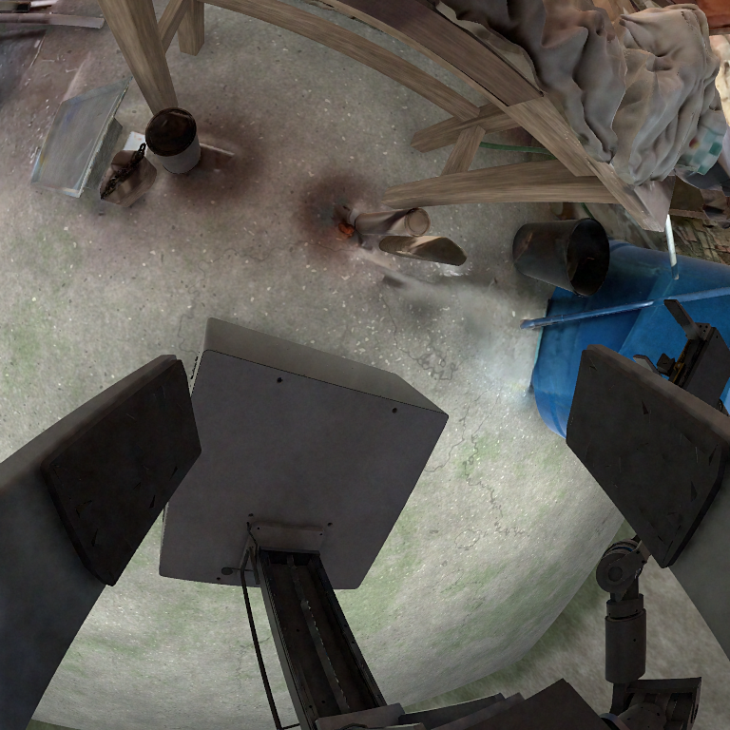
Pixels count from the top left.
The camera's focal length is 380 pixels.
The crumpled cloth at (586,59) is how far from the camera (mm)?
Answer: 192
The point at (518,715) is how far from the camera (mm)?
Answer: 243
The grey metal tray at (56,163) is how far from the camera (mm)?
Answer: 526
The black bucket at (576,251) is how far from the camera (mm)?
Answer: 1096
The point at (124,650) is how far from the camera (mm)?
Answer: 1103
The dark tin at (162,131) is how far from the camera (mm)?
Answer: 528
